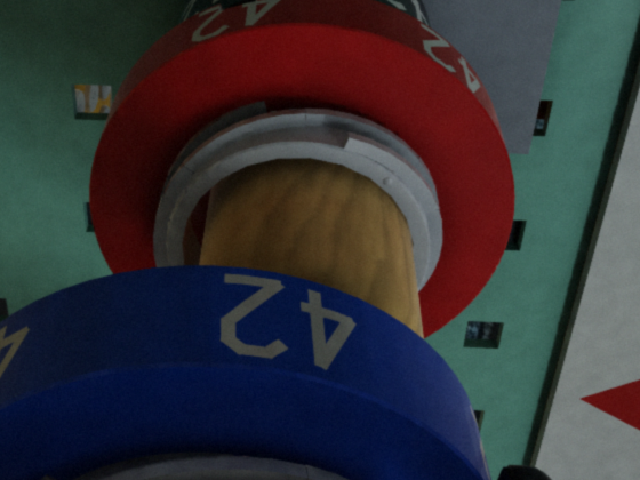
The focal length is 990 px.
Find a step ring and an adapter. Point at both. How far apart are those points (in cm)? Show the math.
Step ring: pixel (90, 381), depth: about 8.3 cm
Adapter: pixel (461, 185), depth: about 14.5 cm
Offset in the image plane: about 5.0 cm
Depth offset = 14.5 - 8.3 = 6.2 cm
Straight-line distance = sqrt(offset in the image plane^2 + depth offset^2) = sqrt(5.0^2 + 6.2^2) = 8.0 cm
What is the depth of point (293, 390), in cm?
8.3
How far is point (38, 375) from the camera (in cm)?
8.5
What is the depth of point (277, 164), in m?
0.137
